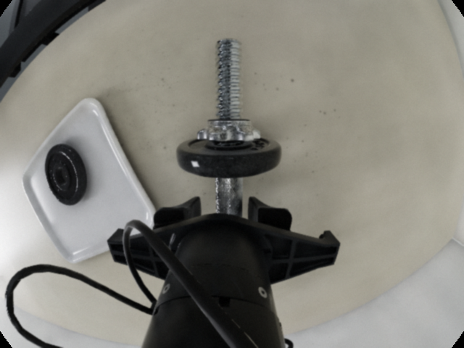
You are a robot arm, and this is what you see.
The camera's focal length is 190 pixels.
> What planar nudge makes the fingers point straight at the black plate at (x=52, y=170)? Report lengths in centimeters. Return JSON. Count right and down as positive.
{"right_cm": -26, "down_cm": -4}
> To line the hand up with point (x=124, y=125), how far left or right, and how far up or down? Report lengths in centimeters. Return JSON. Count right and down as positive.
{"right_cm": -12, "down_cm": -9}
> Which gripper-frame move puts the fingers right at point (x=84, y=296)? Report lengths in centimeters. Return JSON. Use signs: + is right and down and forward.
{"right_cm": -33, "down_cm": 26, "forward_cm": 2}
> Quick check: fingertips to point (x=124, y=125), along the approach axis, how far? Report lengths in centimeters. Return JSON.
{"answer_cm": 3}
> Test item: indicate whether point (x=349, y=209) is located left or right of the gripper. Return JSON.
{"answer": "right"}
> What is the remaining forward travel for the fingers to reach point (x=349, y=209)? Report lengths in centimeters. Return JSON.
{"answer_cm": 3}
